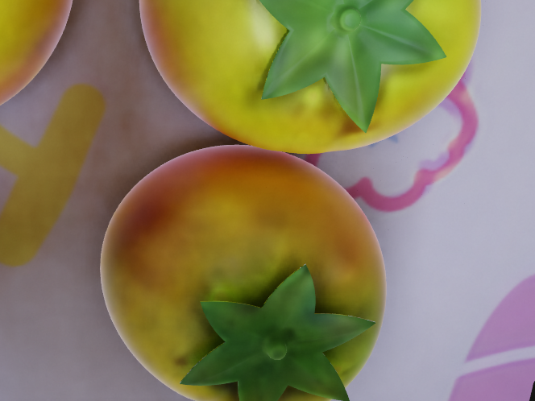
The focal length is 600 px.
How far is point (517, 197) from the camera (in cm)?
20.1
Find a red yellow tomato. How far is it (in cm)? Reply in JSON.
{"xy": [274, 248], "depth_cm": 13.3}
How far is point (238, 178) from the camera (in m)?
0.140
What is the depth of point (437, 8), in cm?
11.6
